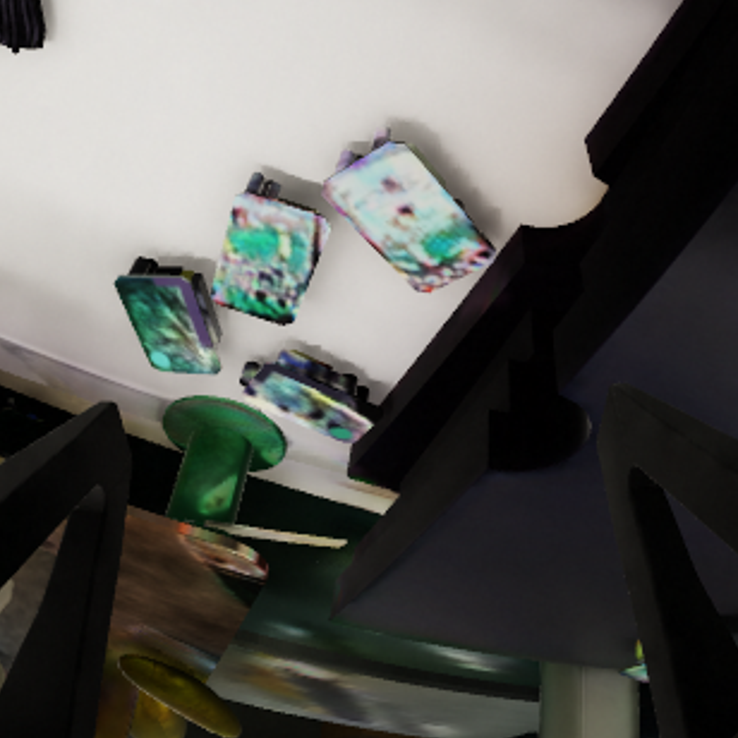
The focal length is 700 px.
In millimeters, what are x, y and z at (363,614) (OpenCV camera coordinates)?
(-3, 129, 353)

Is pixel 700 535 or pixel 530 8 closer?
pixel 530 8

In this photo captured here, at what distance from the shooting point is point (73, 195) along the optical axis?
11.18 inches

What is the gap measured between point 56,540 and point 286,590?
298 millimetres

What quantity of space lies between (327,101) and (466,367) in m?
0.130

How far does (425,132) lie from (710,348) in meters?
0.128

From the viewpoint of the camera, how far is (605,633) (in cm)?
35.2

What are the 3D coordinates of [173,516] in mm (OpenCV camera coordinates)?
(-103, 80, 361)

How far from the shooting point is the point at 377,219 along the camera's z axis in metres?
0.254

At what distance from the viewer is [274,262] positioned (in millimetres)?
277

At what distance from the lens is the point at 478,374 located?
0.308m

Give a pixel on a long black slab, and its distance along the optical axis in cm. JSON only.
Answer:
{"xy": [415, 410], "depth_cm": 33.4}

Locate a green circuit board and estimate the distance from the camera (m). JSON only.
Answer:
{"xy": [276, 281], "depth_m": 0.285}

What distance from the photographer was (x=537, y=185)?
0.255m

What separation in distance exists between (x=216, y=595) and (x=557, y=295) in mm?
275

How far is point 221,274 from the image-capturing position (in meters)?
0.286

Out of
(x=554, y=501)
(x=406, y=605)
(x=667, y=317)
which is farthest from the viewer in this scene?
(x=406, y=605)

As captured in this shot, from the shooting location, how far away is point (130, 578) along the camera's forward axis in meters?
0.414

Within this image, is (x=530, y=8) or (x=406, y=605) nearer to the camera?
(x=530, y=8)
